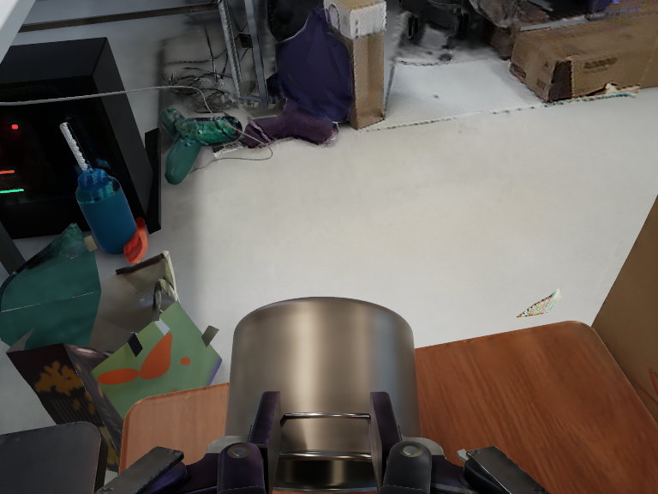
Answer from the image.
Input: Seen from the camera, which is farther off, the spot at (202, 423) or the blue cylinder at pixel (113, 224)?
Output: the blue cylinder at pixel (113, 224)
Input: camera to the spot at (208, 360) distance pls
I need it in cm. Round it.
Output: 123 centimetres
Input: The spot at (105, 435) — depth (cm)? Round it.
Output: 104 centimetres
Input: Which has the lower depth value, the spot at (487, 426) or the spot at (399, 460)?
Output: the spot at (399, 460)
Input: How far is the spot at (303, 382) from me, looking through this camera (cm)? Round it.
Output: 22 centimetres
